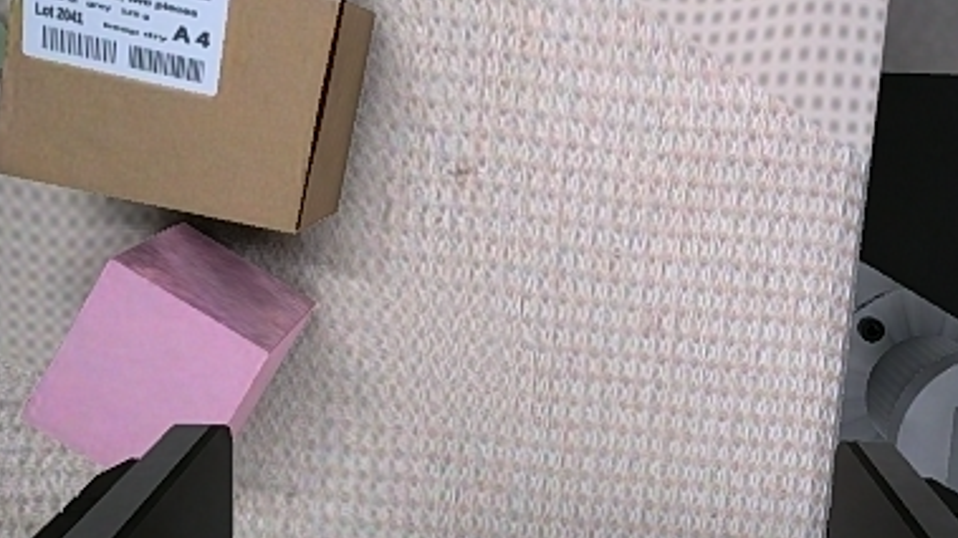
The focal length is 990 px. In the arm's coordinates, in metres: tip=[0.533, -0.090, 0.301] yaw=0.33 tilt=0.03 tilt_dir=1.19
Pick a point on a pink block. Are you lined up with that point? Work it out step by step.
Pink block: pixel (112, 392)
Spot straight below the gripper: (531, 201)
Gap right in the picture: about -0.154 m
Gap up in the picture: about -0.067 m
Picture right, in the arm's axes = (cos(yaw), sin(yaw)) = (cos(0.33), sin(0.33)) = (0.946, 0.324)
Picture up, in the arm's axes = (-sin(yaw), cos(yaw)) = (-0.324, 0.946)
Move = gap right * picture right + gap up * picture up = -0.154 * (0.946, 0.324) + (-0.067) * (-0.324, 0.946) = (-0.124, -0.113) m
New position = tip + move = (0.533, -0.090) + (-0.124, -0.113) = (0.409, -0.203) m
Distance to move = sqrt((-0.124)^2 + (-0.113)^2) = 0.168 m
Lined up (within 0.02 m)? 0.168 >= 0.02, so no
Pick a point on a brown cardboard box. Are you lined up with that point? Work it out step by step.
Brown cardboard box: pixel (198, 74)
Spot straight below the gripper: (531, 201)
Gap right in the picture: about -0.125 m
Gap up in the picture: about 0.052 m
Picture right, in the arm's axes = (cos(yaw), sin(yaw)) = (cos(0.33), sin(0.33)) = (0.946, 0.324)
Picture up, in the arm's axes = (-sin(yaw), cos(yaw)) = (-0.324, 0.946)
Move = gap right * picture right + gap up * picture up = -0.125 * (0.946, 0.324) + 0.052 * (-0.324, 0.946) = (-0.135, 0.009) m
New position = tip + move = (0.533, -0.090) + (-0.135, 0.009) = (0.398, -0.081) m
Distance to move = sqrt((-0.135)^2 + 0.009^2) = 0.135 m
Lined up (within 0.02 m)? 0.135 >= 0.02, so no
